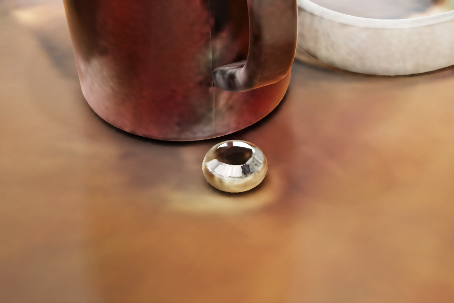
- the small shiny bead at pixel (231, 169) how wide
[A] 4.0 cm [B] 1.8 cm
- [B] 1.8 cm
